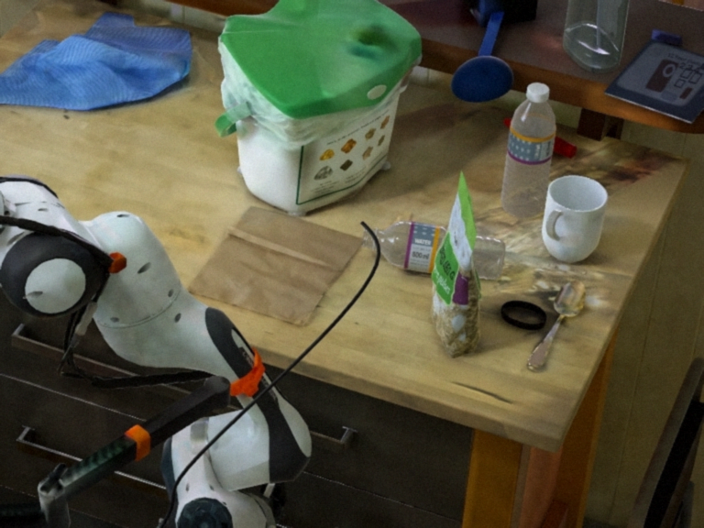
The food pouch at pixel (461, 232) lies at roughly 2.52 m from the camera.
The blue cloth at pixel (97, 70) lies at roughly 3.01 m from the camera.
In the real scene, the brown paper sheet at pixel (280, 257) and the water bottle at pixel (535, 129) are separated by 0.38 m, point to point.
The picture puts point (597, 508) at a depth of 3.54 m.
